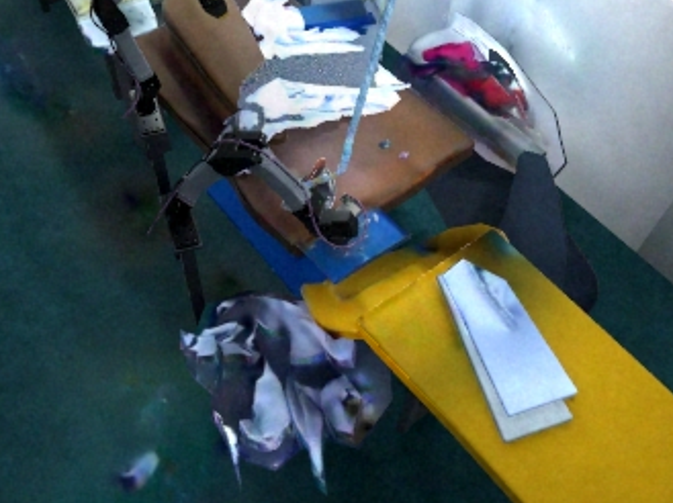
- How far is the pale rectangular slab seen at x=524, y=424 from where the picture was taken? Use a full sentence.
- Seen from the camera, the pale rectangular slab seen at x=524, y=424 lies at a depth of 1.65 meters.
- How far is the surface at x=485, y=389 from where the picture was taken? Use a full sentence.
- Seen from the camera, the surface at x=485, y=389 lies at a depth of 1.69 meters.
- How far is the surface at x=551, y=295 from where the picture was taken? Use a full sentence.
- Seen from the camera, the surface at x=551, y=295 lies at a depth of 1.89 meters.
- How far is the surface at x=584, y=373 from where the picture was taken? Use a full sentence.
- Seen from the camera, the surface at x=584, y=373 lies at a depth of 1.76 meters.
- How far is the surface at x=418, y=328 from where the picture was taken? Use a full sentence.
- Seen from the camera, the surface at x=418, y=328 lies at a depth of 1.80 meters.
